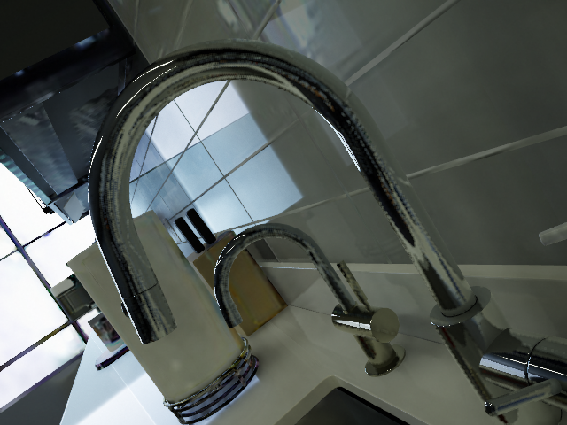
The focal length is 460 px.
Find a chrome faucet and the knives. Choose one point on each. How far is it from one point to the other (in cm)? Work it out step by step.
Chrome faucet: at (539, 366), depth: about 29.3 cm
Knives: at (180, 221), depth: about 96.9 cm
Gap in the image plane: about 38.9 cm
Depth gap = 96.9 - 29.3 = 67.6 cm
Straight-line distance = sqrt(gap in the image plane^2 + depth gap^2) = sqrt(38.9^2 + 67.6^2) = 78.0 cm
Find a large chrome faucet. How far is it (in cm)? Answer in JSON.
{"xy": [430, 259], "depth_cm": 33.9}
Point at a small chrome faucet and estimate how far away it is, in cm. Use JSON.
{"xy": [366, 322], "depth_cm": 50.9}
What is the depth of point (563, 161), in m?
0.293
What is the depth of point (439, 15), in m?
0.304
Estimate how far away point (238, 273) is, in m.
0.970
